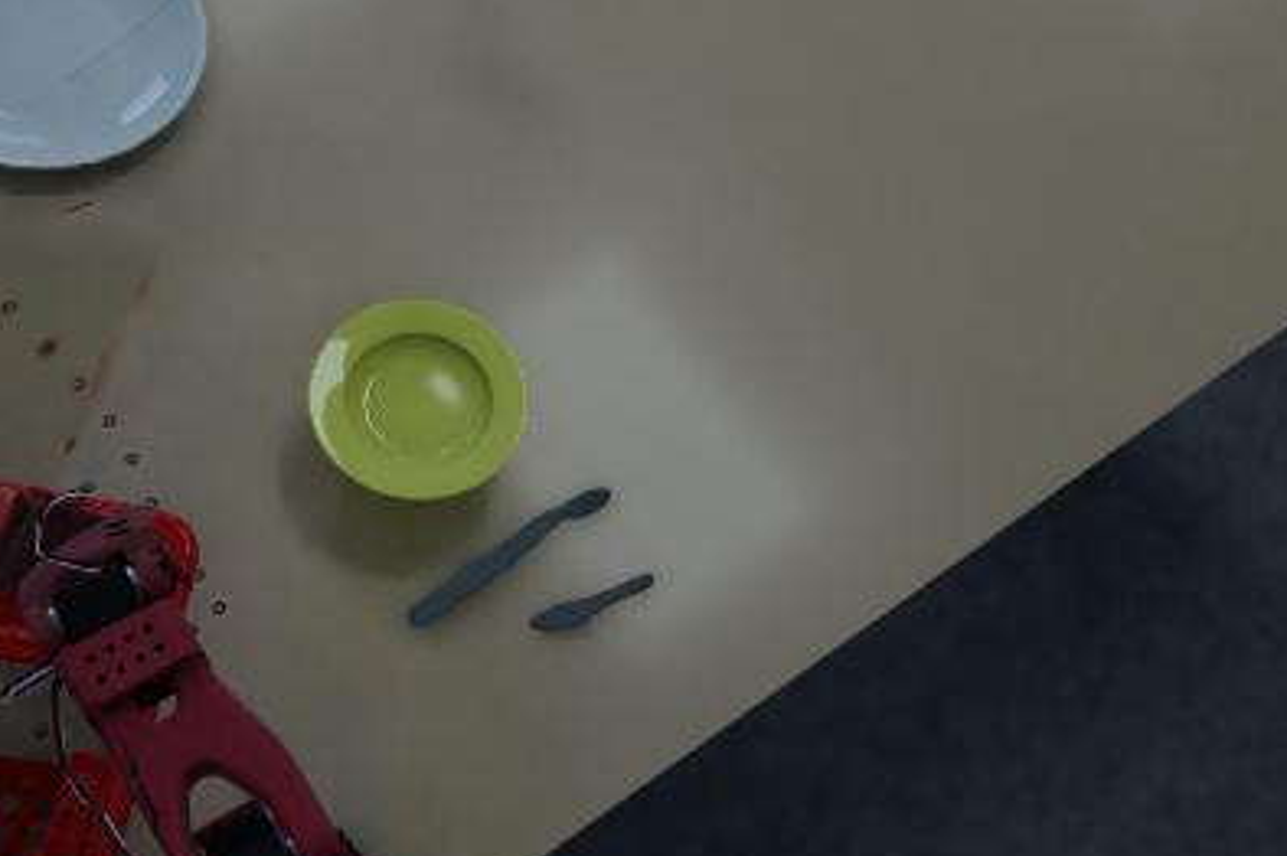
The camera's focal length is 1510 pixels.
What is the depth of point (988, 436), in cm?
106.0
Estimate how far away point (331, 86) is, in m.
1.021
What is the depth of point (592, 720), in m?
0.921
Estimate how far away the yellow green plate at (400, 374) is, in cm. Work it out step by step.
Real size ≈ 12.8 cm
Edges: (307, 400), (529, 400)
Apparent size = 529 − 307 = 222 px
Distance = focal length × real size ÷ apparent size = 1510 × 12.8 ÷ 222 = 87.1 cm
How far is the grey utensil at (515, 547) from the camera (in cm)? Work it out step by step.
Real size ≈ 14.7 cm
Edges: (408, 620), (606, 487)
Apparent size = √((606 − 408)² + (620 − 487)²) = 239 px
Distance = focal length × real size ÷ apparent size = 1510 × 14.7 ÷ 239 = 92.9 cm
